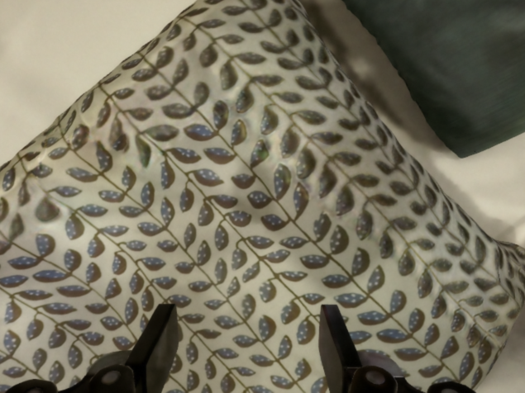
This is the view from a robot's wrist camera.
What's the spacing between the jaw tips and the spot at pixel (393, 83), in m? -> About 0.318m straight-line.
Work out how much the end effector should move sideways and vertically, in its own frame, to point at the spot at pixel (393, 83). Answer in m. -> Go 0.149m to the right and 0.121m up.
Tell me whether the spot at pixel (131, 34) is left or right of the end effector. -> Going by the photo, left.
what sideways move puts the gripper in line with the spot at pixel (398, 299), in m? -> 0.104m to the right, roughly.
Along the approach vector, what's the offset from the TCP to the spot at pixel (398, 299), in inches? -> 3.5in in the pointing direction.
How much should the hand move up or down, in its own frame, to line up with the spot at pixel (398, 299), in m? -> It's 0.042m down in the gripper's frame.
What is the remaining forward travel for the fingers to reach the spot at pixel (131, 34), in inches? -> Close to 10.5in.
